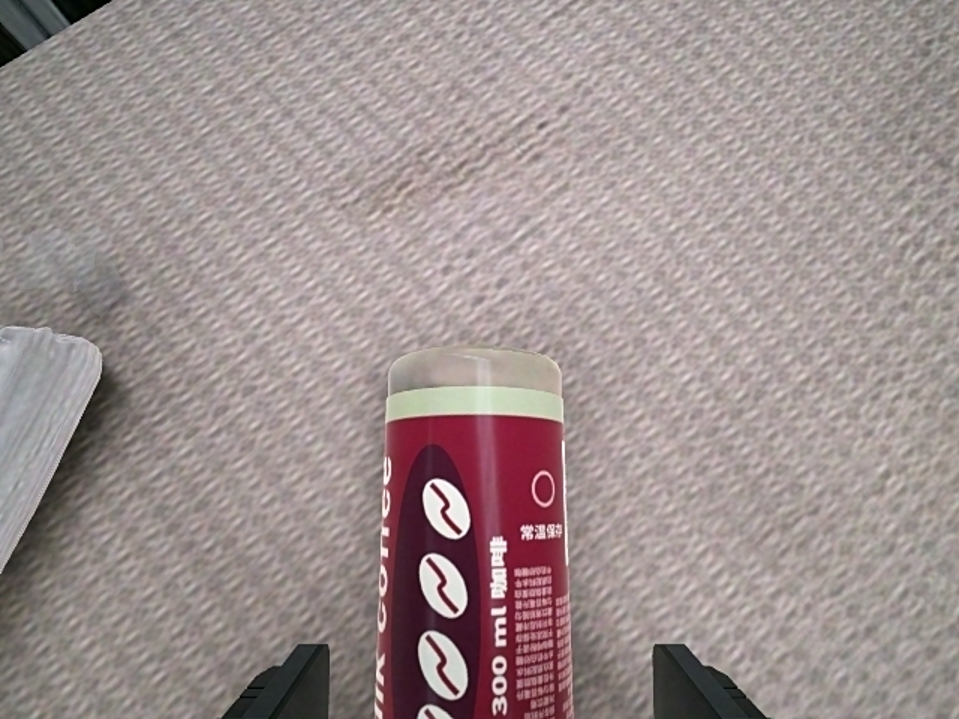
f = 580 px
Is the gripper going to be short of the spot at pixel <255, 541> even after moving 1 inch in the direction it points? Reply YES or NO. YES.
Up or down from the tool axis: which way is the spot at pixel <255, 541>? In the gripper's frame, pointing straight at the spot at pixel <255, 541> requires the gripper to move up.
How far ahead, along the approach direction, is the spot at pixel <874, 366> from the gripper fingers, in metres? About 0.057 metres, forward only.
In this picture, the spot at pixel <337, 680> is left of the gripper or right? That's left.
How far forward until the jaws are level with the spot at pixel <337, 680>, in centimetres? About 4.2 centimetres along the axis.
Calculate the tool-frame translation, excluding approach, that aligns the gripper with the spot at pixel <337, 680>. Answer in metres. Shift 0.048 metres to the left and 0.020 metres down.
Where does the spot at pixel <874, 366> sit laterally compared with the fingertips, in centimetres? That's 13.9 centimetres to the right.
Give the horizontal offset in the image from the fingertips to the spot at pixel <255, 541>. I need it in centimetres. From here, 7.8 centimetres to the left.
